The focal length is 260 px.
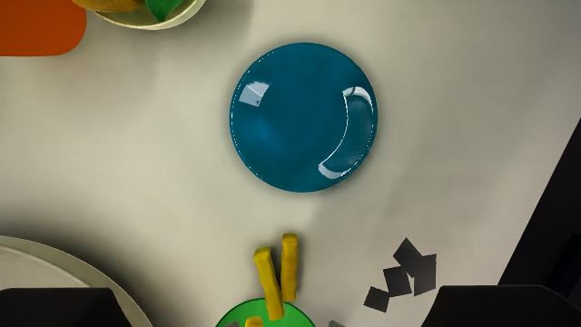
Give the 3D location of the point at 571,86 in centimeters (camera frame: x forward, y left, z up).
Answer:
(18.2, -19.8, 5.4)

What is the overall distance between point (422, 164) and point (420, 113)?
0.038 m

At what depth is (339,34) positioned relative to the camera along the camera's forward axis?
0.173 m

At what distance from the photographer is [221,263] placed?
0.201 m

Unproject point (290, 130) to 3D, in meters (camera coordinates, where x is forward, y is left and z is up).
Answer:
(0.181, 0.000, 0.023)

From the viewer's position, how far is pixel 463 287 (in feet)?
0.142

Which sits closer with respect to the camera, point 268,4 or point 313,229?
point 268,4

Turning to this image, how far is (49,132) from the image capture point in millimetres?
180

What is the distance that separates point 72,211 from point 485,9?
1.055 feet

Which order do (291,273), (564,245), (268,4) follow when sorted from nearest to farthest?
(268,4) < (291,273) < (564,245)

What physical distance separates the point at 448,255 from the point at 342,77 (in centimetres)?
16.1

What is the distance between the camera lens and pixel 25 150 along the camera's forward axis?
0.182 metres

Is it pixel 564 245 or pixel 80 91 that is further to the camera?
pixel 564 245

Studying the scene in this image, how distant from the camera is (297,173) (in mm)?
183

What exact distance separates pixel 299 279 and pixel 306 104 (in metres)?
0.135

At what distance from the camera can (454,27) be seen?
0.173 meters

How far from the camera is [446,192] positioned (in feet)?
0.636
